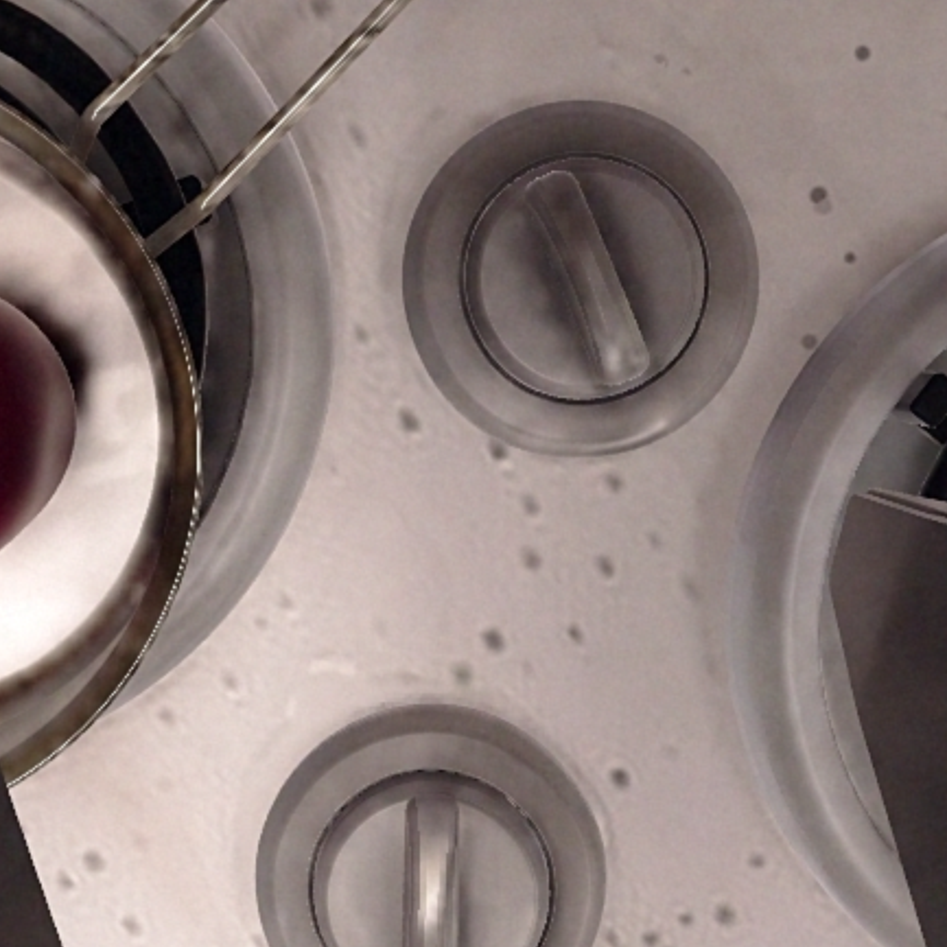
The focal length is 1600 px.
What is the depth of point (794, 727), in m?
0.24
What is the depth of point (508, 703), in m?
0.25
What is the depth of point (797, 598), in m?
0.23
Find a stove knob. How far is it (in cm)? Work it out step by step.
Location: (628, 259)
Opposite edges: (530, 170), (637, 384)
Size in pixels = sqrt((637 - 530)**2 + (384 - 170)**2) = 239 px
Real size ~ 3.5 cm
Depth = focal length * real size / size in pixels = 1600 * 3.5 / 239 = 23.4 cm
